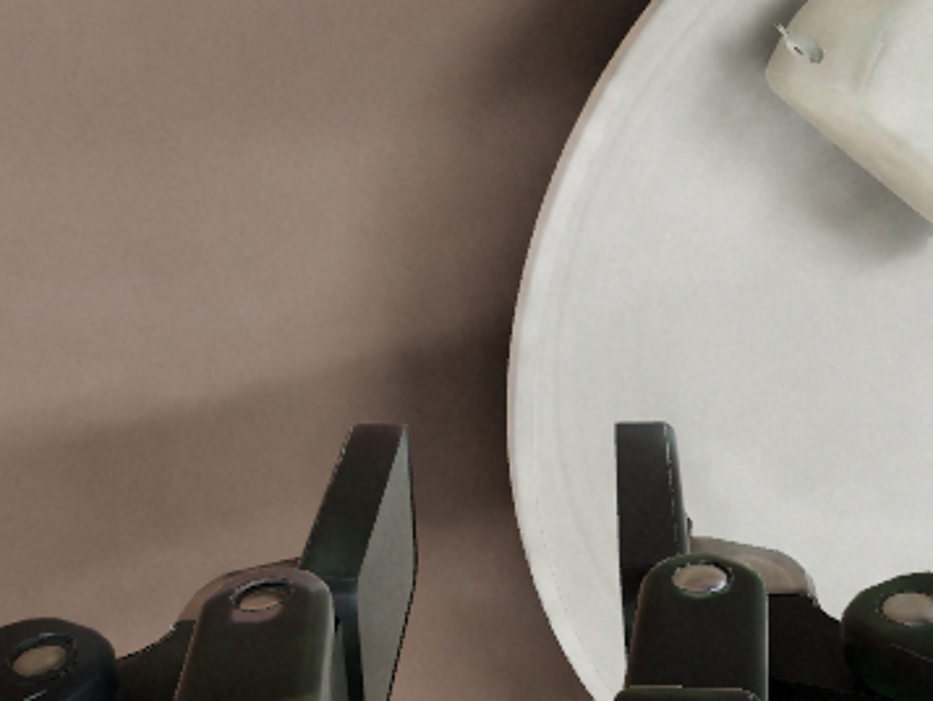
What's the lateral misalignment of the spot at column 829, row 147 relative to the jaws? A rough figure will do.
2 in right
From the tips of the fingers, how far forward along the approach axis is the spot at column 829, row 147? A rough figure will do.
about 4 in
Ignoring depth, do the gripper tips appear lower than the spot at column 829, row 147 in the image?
yes
